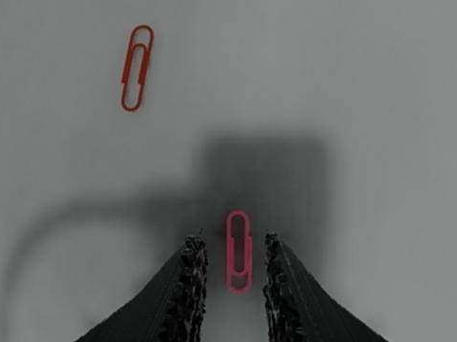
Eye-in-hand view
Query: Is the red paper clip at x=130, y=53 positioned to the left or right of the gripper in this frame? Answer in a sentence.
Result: With the gripper as reference, the red paper clip at x=130, y=53 sits to the left.
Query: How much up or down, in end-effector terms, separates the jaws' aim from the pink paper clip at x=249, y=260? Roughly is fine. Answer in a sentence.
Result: The gripper's vertical error to the pink paper clip at x=249, y=260, expressed in its own frame, is 1 cm down.
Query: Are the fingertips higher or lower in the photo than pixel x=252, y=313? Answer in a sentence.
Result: In the photo, the fingertips appear higher than pixel x=252, y=313.
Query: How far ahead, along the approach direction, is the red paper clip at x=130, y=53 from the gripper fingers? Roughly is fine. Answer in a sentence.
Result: The remaining forward travel before the fingers are even with the red paper clip at x=130, y=53 is 3 cm.
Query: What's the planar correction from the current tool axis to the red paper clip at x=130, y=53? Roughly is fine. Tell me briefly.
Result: You'd move 3 cm to the left and 5 cm up.
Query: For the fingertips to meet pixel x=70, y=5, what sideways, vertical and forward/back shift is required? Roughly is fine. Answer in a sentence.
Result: The hand-frame displacement from the fingertips to pixel x=70, y=5 is 6 cm to the left, 7 cm up and 4 cm forward.
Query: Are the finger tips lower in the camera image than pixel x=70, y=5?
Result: Yes.
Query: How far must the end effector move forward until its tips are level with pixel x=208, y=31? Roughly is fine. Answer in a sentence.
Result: The approach-axis offset between the TCP and pixel x=208, y=31 is 4 cm.
